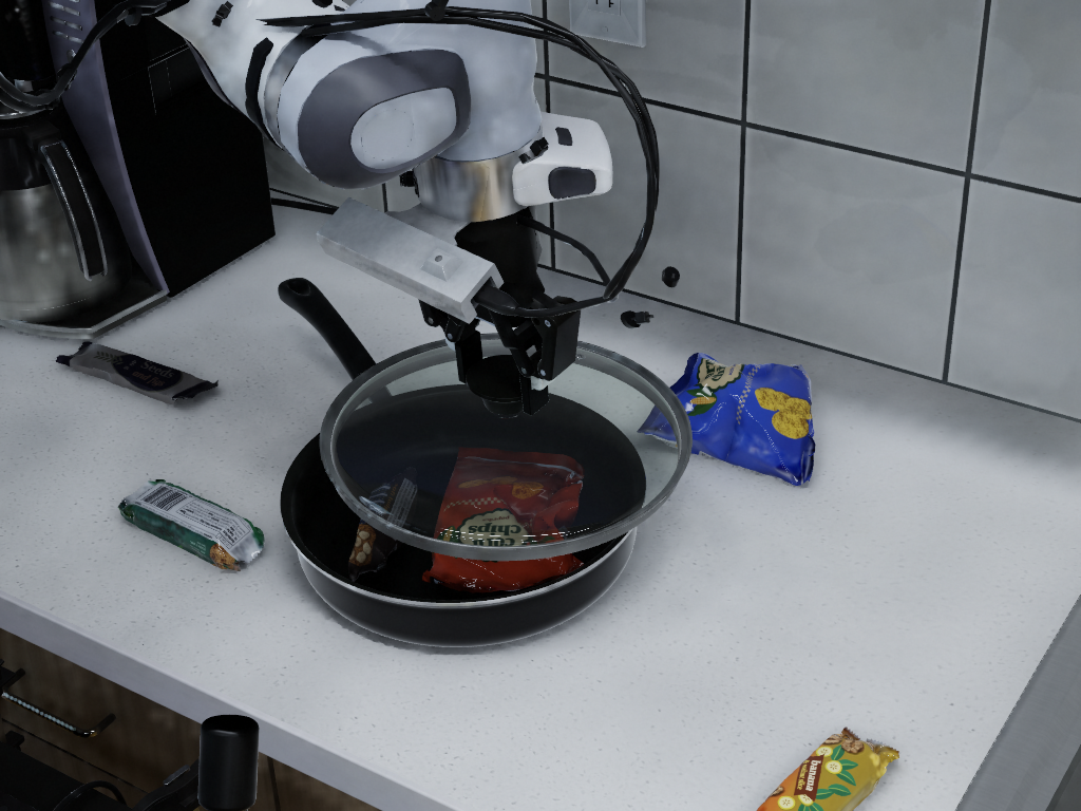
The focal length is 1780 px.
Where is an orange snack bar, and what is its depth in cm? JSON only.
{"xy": [832, 778], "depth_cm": 113.8}
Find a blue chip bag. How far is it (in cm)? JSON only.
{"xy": [750, 418], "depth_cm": 143.9}
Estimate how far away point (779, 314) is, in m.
1.613
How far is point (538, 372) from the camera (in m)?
1.236
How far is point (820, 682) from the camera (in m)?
1.248
